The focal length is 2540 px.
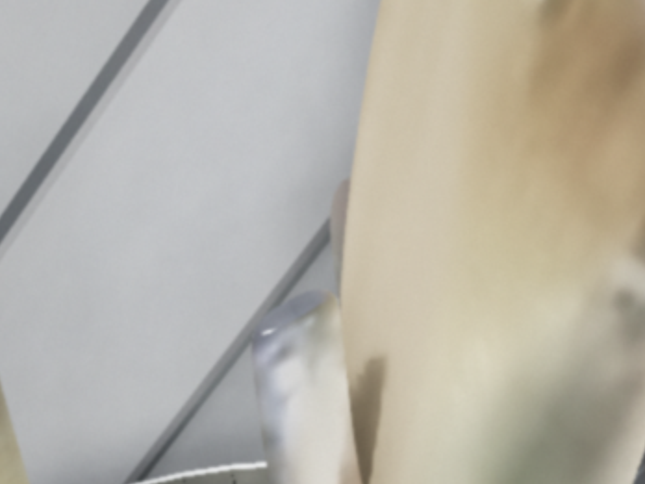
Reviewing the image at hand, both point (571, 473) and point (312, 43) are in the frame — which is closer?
point (571, 473)

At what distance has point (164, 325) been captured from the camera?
0.496 m

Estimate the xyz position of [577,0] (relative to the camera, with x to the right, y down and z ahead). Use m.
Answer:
(0.039, -0.037, 0.395)

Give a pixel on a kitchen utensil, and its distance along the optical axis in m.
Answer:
(310, 323), 0.403 m

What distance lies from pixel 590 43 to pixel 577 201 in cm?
2.5

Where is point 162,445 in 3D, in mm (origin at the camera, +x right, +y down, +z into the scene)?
(-33, 42, 517)

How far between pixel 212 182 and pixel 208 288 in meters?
0.026

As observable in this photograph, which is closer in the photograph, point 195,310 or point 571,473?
point 571,473

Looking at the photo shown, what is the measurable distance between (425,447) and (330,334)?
0.035 m

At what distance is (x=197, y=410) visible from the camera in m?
0.515

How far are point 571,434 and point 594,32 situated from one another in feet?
0.211

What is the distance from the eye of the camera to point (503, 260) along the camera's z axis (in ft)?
1.359

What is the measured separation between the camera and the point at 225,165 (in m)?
0.473

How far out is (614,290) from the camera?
0.396 m

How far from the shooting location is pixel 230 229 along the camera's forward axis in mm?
484

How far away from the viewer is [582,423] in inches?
15.89

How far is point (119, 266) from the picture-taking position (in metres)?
0.483

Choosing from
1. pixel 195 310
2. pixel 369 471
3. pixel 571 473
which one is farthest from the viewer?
pixel 195 310
